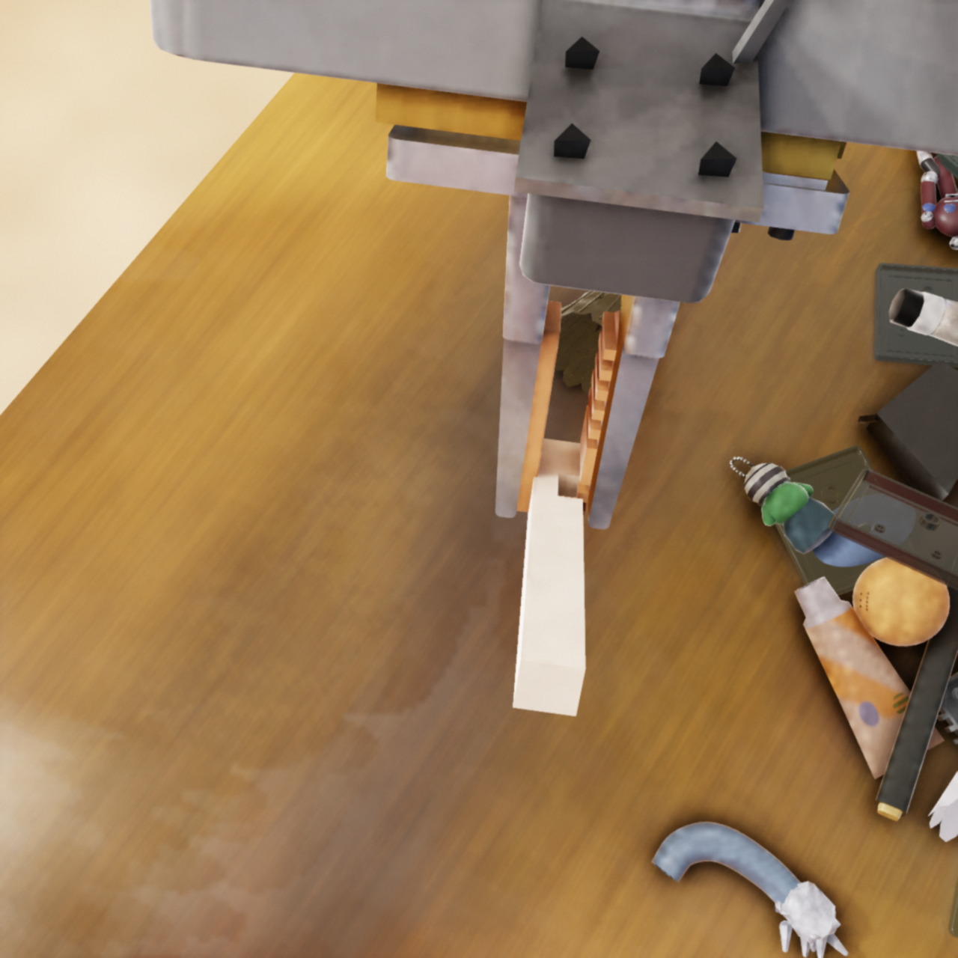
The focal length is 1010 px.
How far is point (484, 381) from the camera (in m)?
0.51
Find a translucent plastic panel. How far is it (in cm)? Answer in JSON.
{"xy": [923, 517], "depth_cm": 44.2}
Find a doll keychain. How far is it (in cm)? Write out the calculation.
Pixel: (801, 525)
Edge pixels: (739, 456), (823, 541)
Size in the image = sqrt((823 - 739)**2 + (541 - 456)**2) = 120 px
Actual size ~ 5.8 cm
Distance from the camera = focal length * actual size / size in the image = 1010 * 5.8 / 120 = 48.8 cm
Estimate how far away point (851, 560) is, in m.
0.45
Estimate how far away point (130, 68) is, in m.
1.60
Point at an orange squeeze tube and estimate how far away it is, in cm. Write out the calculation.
Pixel: (876, 715)
Edge pixels: (840, 703), (899, 675)
Size in the image = sqrt((899 - 840)**2 + (703 - 675)**2) = 65 px
Actual size ~ 2.8 cm
Distance from the camera = focal length * actual size / size in the image = 1010 * 2.8 / 65 = 43.5 cm
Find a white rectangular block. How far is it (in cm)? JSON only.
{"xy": [548, 570], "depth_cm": 16.2}
